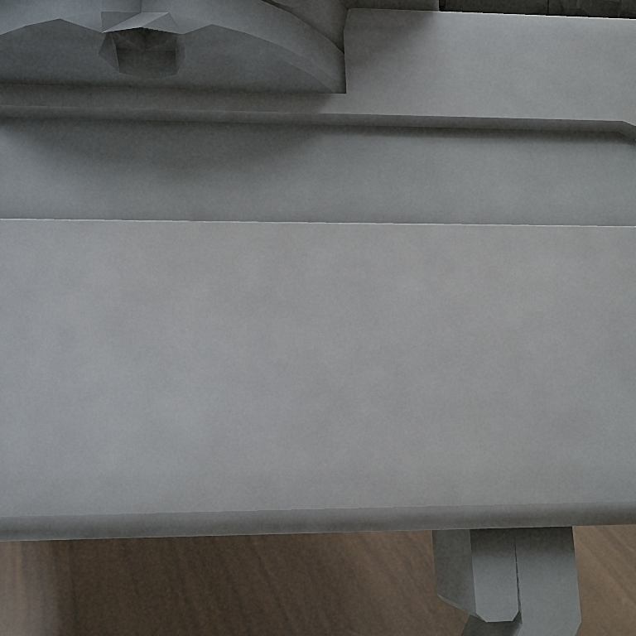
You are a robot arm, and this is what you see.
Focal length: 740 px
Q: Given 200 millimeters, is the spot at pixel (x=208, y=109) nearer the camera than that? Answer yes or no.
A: yes
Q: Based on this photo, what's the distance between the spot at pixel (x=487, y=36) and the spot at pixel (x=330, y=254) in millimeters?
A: 40 millimeters
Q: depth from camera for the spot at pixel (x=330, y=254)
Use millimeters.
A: 95 millimeters
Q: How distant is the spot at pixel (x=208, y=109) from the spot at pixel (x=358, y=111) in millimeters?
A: 20 millimeters
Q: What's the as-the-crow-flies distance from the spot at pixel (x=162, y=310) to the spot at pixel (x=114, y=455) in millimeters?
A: 18 millimeters
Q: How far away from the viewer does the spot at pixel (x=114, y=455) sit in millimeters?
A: 86 millimeters
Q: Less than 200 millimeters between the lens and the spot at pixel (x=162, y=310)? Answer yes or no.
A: yes
